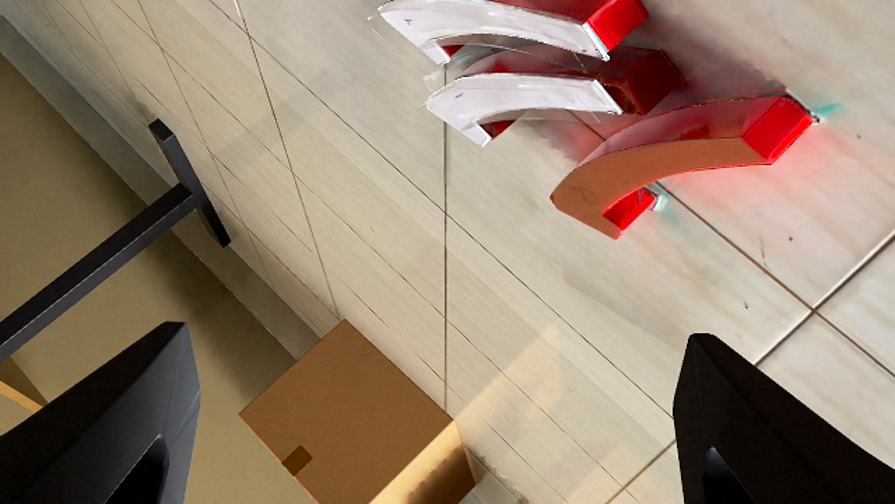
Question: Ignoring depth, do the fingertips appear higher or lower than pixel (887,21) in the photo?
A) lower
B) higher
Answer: A

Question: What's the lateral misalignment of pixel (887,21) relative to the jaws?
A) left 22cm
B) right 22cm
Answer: B

